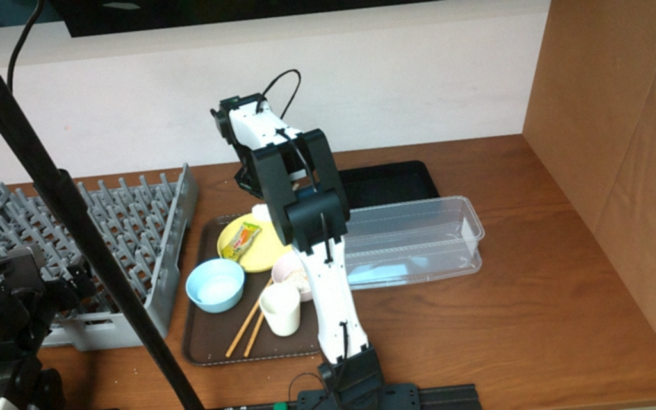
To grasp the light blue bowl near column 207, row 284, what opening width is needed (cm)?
12.0

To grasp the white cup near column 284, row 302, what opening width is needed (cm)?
7.2

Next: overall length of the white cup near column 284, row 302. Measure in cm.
10.1

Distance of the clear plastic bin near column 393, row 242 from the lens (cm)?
108.3

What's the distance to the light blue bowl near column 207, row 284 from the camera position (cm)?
103.3

